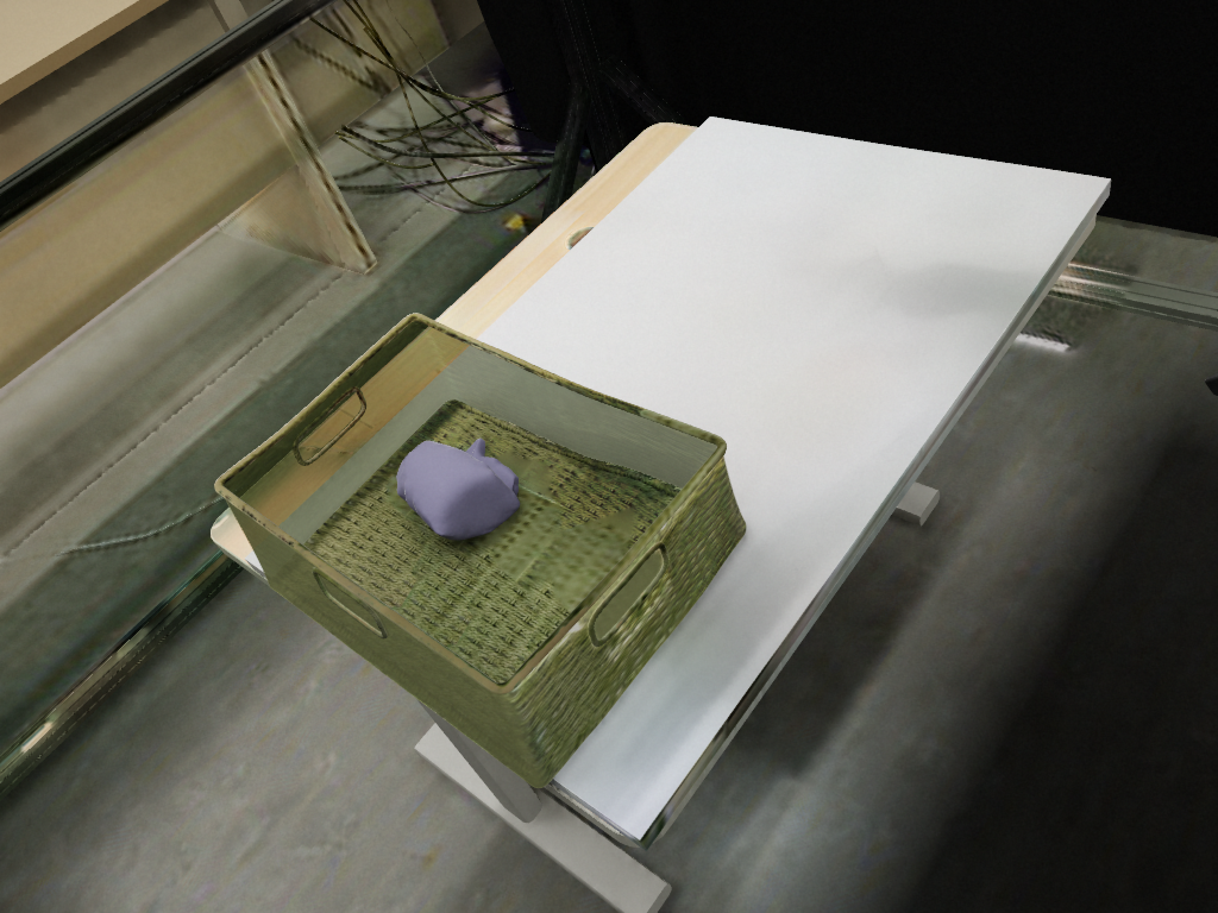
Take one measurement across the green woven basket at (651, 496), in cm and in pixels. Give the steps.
Physical size ≈ 28.8 cm
Edge pixels: (365, 660), (576, 383)
Apparent size = √((576 − 365)² + (660 − 383)²) = 348 px
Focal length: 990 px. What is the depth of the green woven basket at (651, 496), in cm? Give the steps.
Distance from the camera = focal length × physical size / apparent size = 990 × 28.8 / 348 = 81.9 cm
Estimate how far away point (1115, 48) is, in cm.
161.9
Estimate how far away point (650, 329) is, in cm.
104.0
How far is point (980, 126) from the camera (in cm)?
186.5
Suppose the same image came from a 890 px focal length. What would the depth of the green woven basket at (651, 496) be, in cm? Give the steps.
Distance from the camera = focal length × physical size / apparent size = 890 × 28.8 / 348 = 73.7 cm
